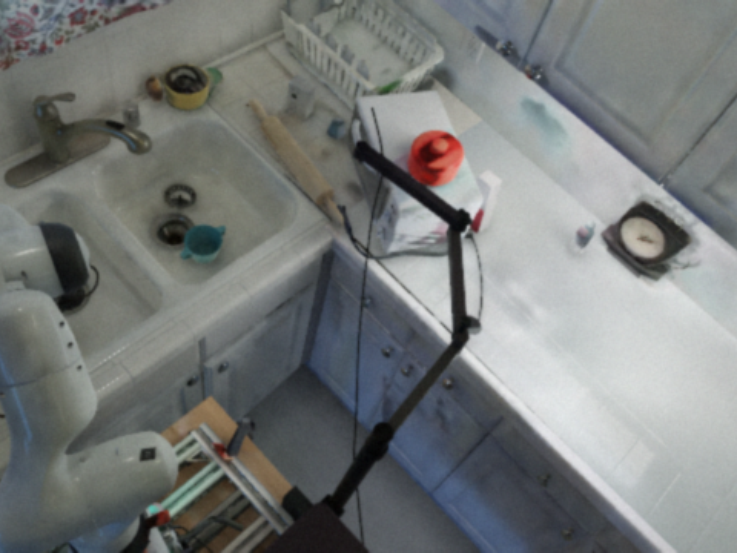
The camera sees the base cabinet door at 504,492 at a depth of 1.91 m.
In the real scene, the point at 180,42 and the base cabinet door at 504,492 are separated by 1.46 m, point to point.
The depth of the faucet at 137,140 is 1.59 m.
The z-distance from the camera to the point at 17,529 is 0.96 m.
Depth-wise, the rolling pin at 287,152 exceeds the point at 687,51 by 0.64 m.
The blue cup at 200,248 is at a depth of 1.93 m.
From the look of it, the point at 168,438 is 1.48 m from the camera.
Taking depth into account, the rolling pin at 287,152 and the blue cup at 200,248 are 0.35 m apart.
